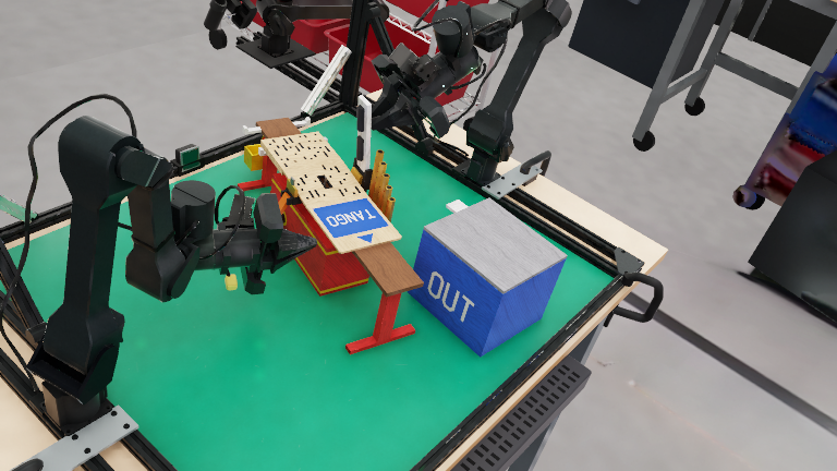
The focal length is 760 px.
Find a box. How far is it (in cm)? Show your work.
Pixel: (470, 286)
Edges: (444, 324), (520, 221)
Apparent size = √((520 - 444)² + (324 - 221)²) = 128 px
Physical size ≈ 21.5 cm
Depth = focal length × physical size / apparent size = 760 × 21.5 / 128 = 127.7 cm
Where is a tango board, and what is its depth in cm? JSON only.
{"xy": [304, 157], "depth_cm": 129.0}
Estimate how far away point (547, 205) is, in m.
1.572
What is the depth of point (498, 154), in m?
1.517
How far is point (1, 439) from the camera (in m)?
0.957
